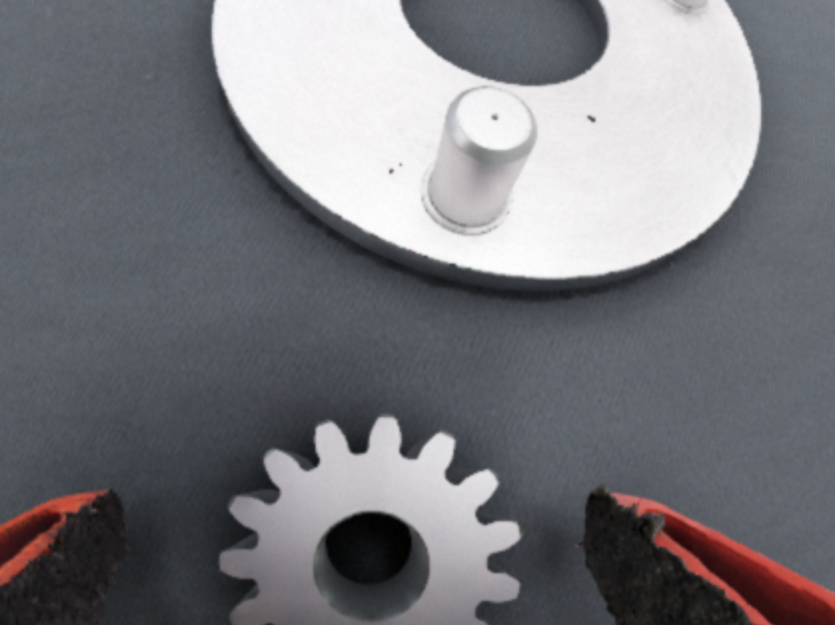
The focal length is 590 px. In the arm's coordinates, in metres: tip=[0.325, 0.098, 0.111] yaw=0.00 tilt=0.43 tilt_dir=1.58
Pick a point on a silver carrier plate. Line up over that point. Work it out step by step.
Silver carrier plate: pixel (366, 136)
Going straight down, the gripper lands at: (354, 535)
Error right in the picture ~ 0.003 m
Error up in the picture ~ 0.074 m
Picture right, in the arm's axes = (cos(yaw), sin(yaw)) = (cos(0.00), sin(0.00)) = (1.000, 0.000)
Picture up, in the arm's axes = (-sin(yaw), cos(yaw)) = (0.000, 1.000)
Move = error right * picture right + error up * picture up = 0.003 * (1.000, 0.000) + 0.074 * (0.000, 1.000) = (0.003, 0.074) m
Goal = tip + move = (0.325, 0.098) + (0.003, 0.074) = (0.328, 0.172) m
Length of the move = sqrt(0.003**2 + 0.074**2) = 0.074 m
Lined up to begin with (within 0.02 m)? 0.074 >= 0.02, so no
